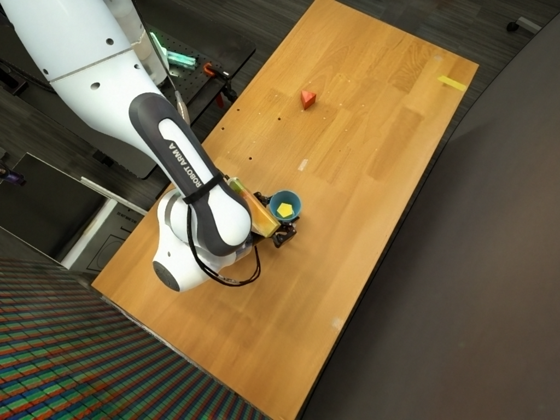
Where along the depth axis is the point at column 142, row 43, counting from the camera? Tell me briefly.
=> Approximately 79 cm.
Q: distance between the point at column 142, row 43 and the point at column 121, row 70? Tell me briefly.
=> About 53 cm apart.
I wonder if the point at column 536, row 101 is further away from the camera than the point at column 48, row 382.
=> yes
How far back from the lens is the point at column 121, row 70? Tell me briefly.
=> Close to 36 cm.
